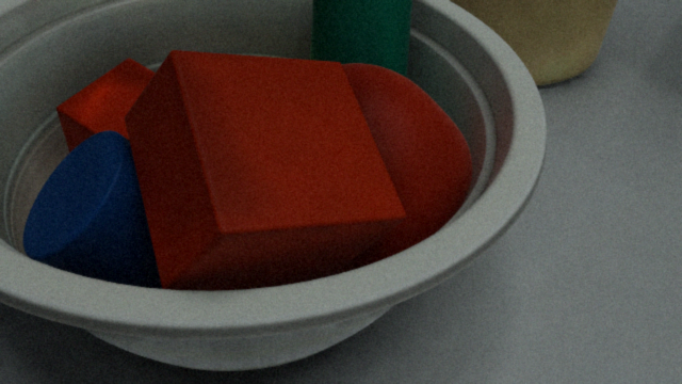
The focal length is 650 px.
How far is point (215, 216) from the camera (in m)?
0.102
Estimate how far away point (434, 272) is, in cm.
11.6
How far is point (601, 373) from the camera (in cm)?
17.4
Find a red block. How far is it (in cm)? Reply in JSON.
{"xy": [307, 173], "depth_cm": 11.5}
